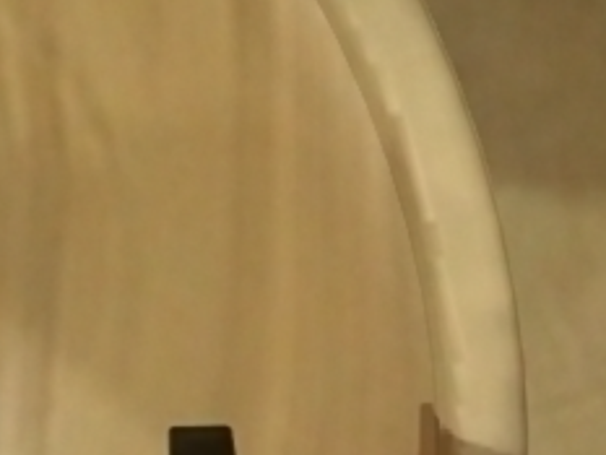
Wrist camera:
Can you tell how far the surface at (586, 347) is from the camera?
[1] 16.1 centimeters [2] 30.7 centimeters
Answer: 2
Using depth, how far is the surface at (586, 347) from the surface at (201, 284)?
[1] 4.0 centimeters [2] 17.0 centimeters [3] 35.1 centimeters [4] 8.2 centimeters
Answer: 4
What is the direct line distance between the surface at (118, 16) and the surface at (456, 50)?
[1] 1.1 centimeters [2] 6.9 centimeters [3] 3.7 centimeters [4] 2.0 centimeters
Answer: 2
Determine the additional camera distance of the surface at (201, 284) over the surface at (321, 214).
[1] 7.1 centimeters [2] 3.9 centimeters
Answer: 2
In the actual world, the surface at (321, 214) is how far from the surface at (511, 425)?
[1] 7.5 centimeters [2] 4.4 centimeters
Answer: 1
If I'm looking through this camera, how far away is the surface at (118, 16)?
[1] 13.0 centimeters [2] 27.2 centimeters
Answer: 2
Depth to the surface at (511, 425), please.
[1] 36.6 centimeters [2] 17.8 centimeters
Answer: 2
